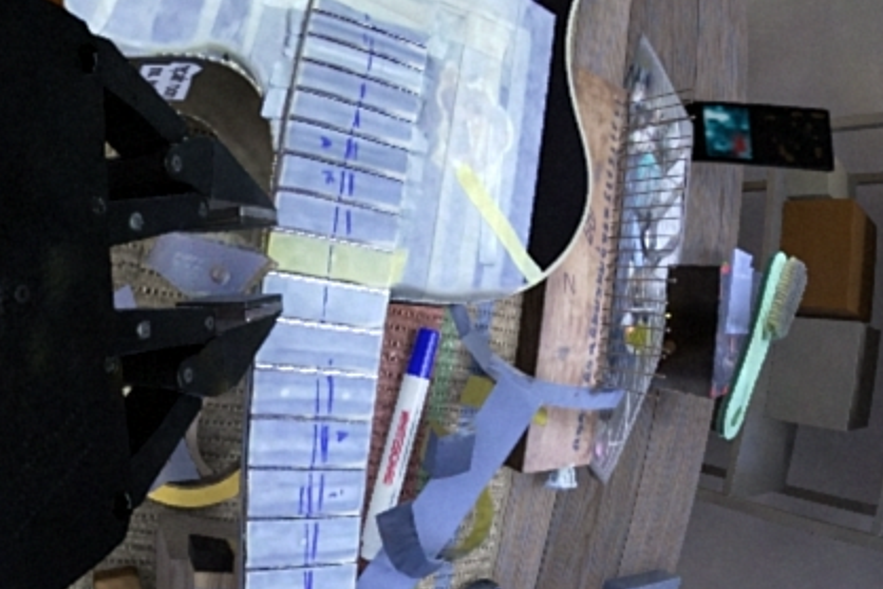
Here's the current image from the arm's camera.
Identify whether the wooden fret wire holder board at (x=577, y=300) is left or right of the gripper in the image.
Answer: right
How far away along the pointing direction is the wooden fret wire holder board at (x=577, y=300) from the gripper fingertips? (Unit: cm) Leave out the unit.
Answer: 24.9
